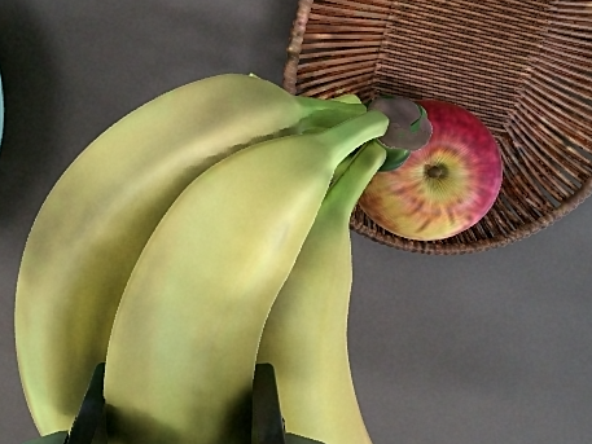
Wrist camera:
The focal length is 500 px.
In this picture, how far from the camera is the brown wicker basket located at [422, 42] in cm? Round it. 29 cm.
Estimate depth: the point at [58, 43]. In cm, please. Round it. 26 cm.
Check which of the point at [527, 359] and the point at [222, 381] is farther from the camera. The point at [527, 359].
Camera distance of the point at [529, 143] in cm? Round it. 33 cm.
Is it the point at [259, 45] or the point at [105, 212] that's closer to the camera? The point at [105, 212].
